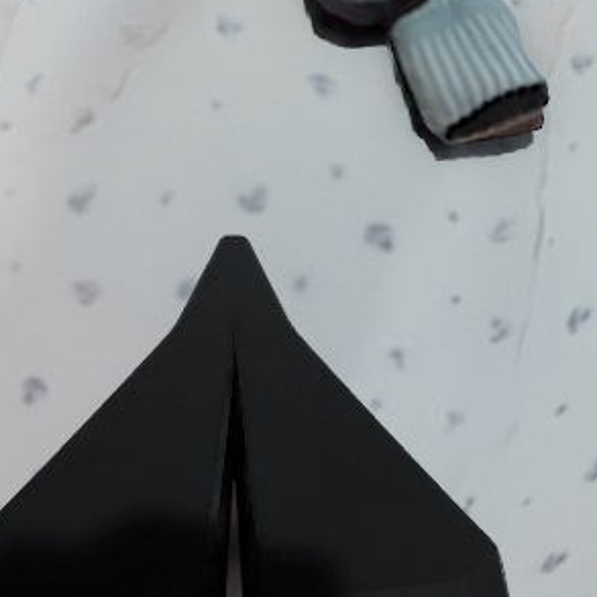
the point at column 231, row 418 distance from viewpoint (mm) = 98
the point at column 92, row 233 depth from viewpoint (mm) = 182
camera-to-point at column 253, row 237 distance (mm) = 187
the point at column 538, row 575 depth value (mm) = 195
the point at column 333, row 127 observed depth (mm) = 190
the point at column 88, row 241 depth from viewpoint (mm) = 182
